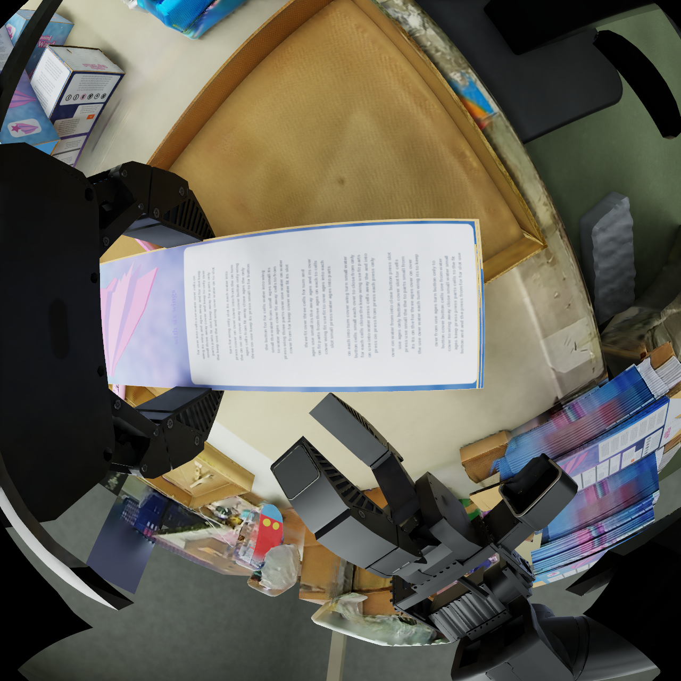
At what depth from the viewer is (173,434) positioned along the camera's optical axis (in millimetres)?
125

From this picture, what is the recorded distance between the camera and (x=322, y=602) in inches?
22.20

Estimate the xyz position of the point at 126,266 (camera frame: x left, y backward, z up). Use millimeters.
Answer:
(138, -170, 48)

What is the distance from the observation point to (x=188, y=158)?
32.4 cm

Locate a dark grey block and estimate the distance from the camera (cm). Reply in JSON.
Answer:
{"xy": [600, 266], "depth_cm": 90.6}

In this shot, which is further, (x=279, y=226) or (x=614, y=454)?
(x=614, y=454)

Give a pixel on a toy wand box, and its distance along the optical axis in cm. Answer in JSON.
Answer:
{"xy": [168, 314], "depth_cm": 16.9}

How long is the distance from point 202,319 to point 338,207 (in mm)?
247

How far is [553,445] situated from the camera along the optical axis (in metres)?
0.461

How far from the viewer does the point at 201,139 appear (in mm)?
309

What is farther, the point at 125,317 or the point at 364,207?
the point at 364,207

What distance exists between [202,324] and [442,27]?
82.5cm

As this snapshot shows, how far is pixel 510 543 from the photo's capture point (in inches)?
7.05

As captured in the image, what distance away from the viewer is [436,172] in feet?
1.029

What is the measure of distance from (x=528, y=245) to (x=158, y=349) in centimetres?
38.6

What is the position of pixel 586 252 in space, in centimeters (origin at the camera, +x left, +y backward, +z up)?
(-96.7, -95.9, 34.5)

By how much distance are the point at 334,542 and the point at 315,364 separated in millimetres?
91

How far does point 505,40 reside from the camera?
434 millimetres

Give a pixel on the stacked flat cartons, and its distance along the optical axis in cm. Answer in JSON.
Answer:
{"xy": [613, 452], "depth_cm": 40.9}

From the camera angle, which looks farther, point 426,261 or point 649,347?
point 649,347
